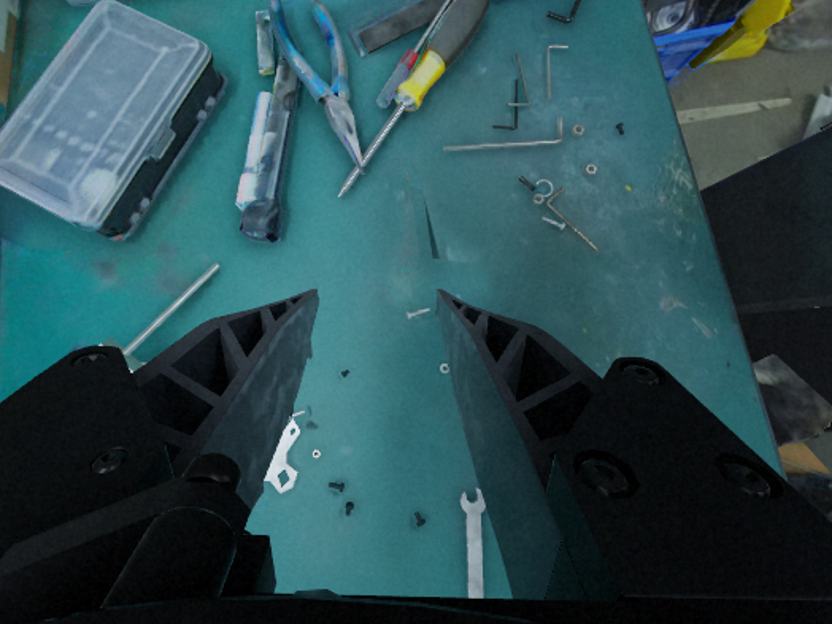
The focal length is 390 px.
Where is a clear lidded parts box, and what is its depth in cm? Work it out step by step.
Location: (96, 150)
Edge pixels: (46, 210), (169, 25)
Size in the image = sqrt((169 - 46)**2 + (210 - 25)**2) = 222 px
Actual size ~ 15.4 cm
Distance = focal length * actual size / size in the image = 390 * 15.4 / 222 = 27.1 cm
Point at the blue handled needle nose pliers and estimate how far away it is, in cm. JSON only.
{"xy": [337, 115], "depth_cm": 30.6}
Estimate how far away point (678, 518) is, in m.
0.036
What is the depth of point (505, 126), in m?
0.323
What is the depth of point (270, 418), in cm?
7.7
